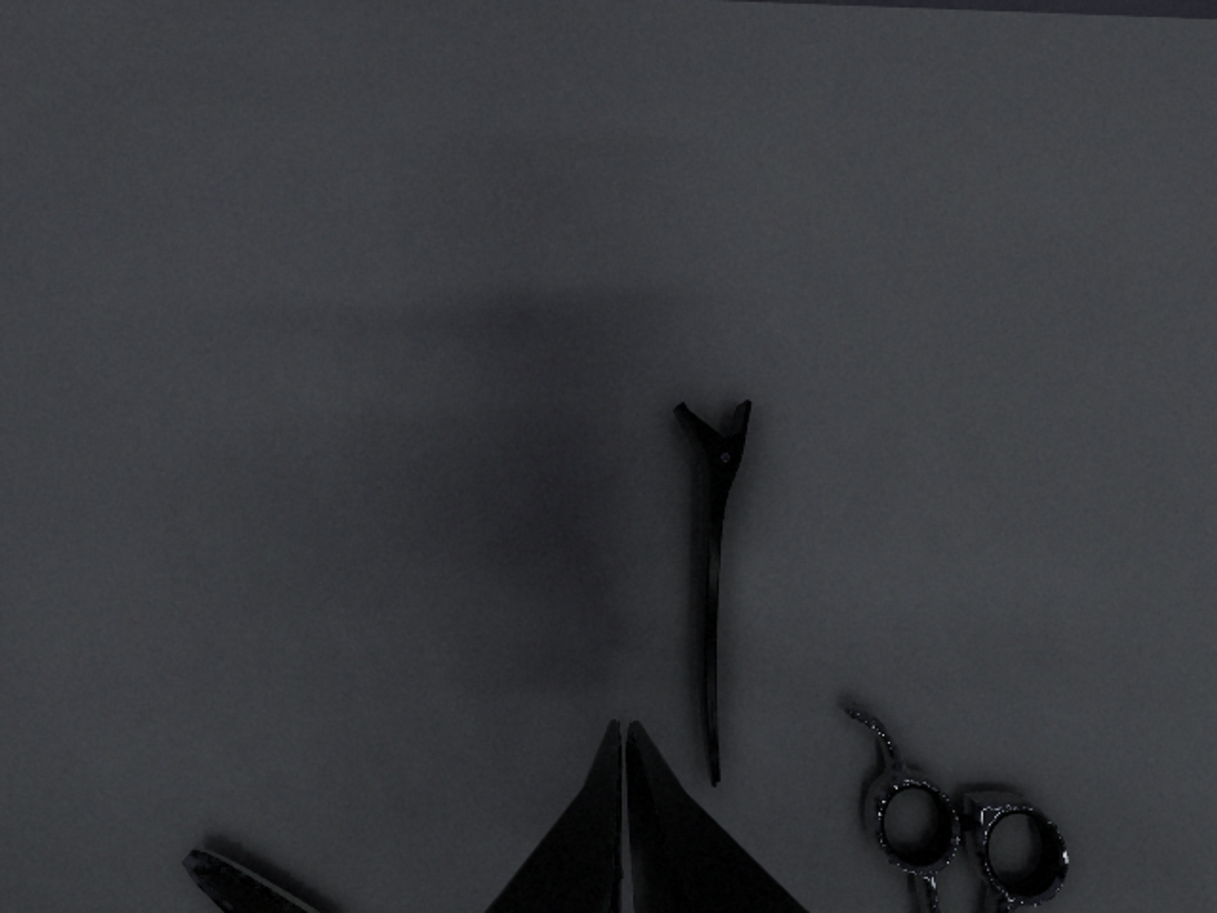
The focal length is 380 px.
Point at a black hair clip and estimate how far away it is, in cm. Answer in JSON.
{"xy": [723, 451], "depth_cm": 11.7}
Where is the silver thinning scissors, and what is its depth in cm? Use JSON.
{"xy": [919, 864], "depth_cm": 10.8}
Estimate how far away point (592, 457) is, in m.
0.128
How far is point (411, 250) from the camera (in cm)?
13.7
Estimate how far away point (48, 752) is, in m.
0.110
